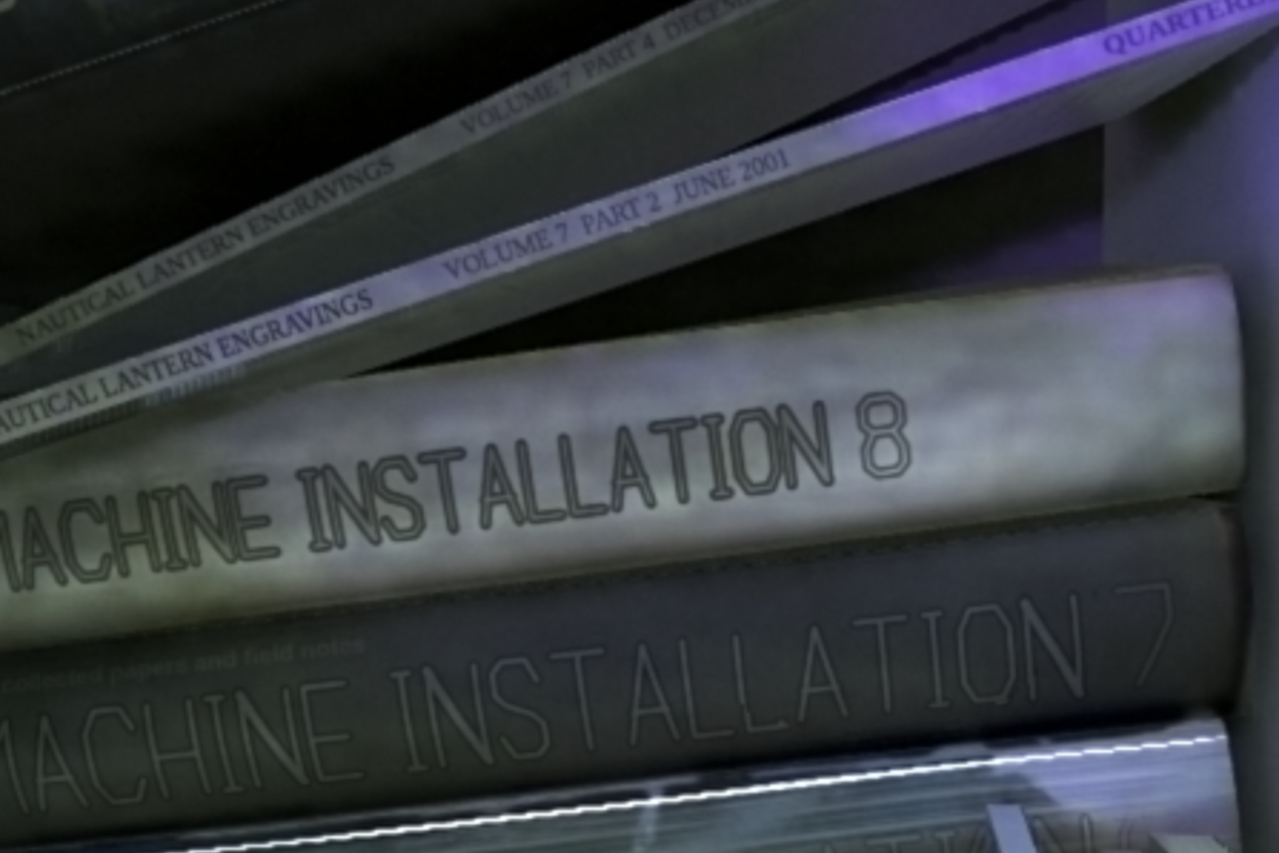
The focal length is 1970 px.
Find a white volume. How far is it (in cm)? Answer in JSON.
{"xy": [842, 459], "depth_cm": 36.1}
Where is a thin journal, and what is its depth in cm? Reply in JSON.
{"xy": [874, 150], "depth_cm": 32.3}
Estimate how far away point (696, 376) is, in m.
0.360
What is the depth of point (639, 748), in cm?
36.7
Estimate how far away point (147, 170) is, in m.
0.373
